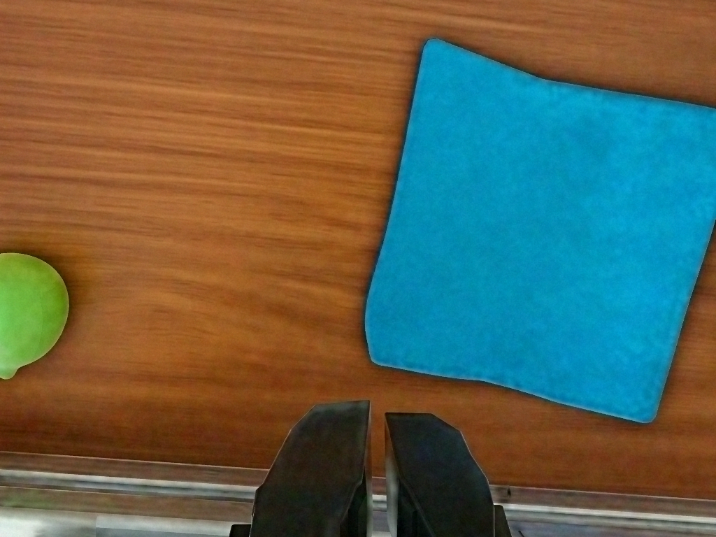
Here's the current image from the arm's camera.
Query: Give the depth of the blue cloth at 603,228 relative to the camera.
Result: It's roughly 0.272 m from the lens.
Query: Less than 0.68 m from the camera: is that where the spot at pixel 398,168 is? Answer yes or no.
Result: yes
Query: What distance separates the spot at pixel 233,126 from the camera?
Result: Close to 0.266 m.
Query: does the spot at pixel 84,448 sit further than 0.15 m away from the lens
Answer yes or no.
Result: yes
